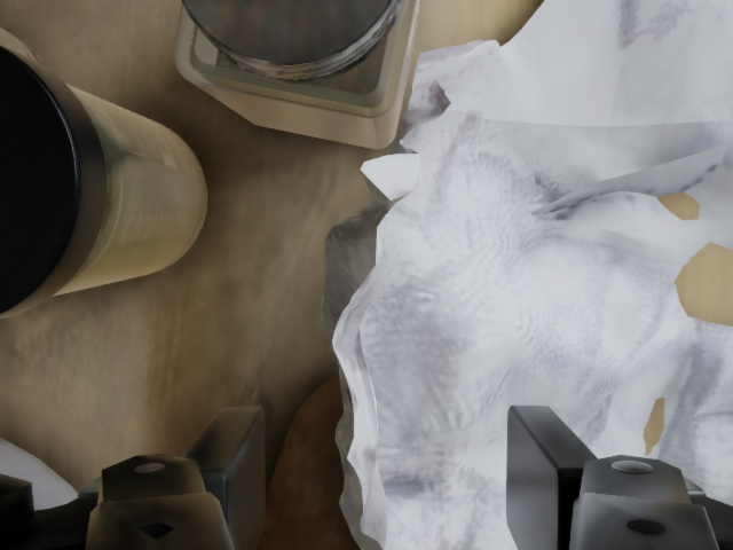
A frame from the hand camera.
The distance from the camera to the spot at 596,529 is 0.068 metres.
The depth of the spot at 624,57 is 0.220 metres.
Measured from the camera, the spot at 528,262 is 0.236 metres away.
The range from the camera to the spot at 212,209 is 0.243 metres.
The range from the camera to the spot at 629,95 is 0.225 metres.
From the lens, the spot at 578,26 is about 0.220 metres away.
